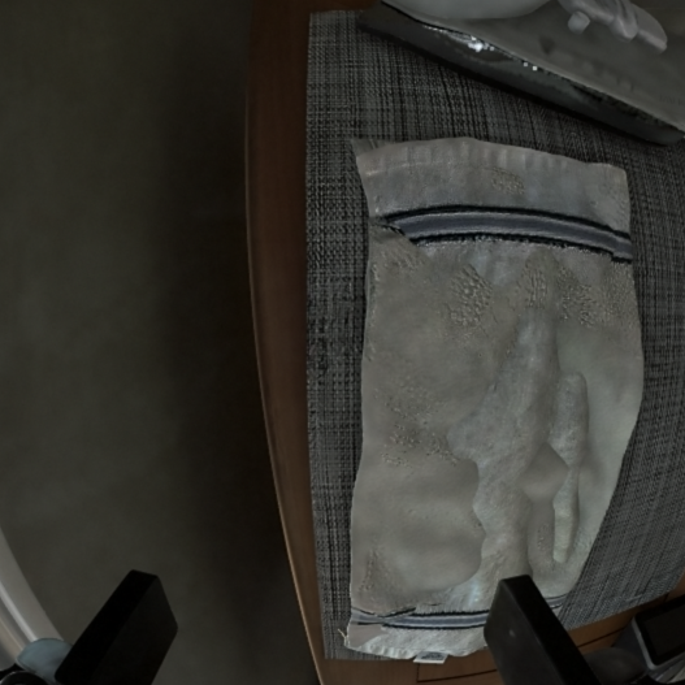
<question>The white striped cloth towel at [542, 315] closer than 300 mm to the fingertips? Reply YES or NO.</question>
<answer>YES.</answer>
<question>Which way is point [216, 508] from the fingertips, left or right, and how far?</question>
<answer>I'd say 10.2 cm left.</answer>
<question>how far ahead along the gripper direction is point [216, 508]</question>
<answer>17.4 cm more.</answer>
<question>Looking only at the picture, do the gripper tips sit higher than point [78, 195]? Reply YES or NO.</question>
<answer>NO.</answer>
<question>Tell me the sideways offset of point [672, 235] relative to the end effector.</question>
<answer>Best guess: 21.2 cm right.</answer>
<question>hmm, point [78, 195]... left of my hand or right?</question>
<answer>My answer: left.</answer>
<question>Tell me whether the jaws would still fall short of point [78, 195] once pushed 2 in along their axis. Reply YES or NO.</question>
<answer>YES.</answer>
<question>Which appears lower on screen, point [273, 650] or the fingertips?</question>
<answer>In the image, point [273, 650] appears lower than the fingertips.</answer>
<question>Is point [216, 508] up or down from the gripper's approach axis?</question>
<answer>It's down in the gripper's frame.</answer>
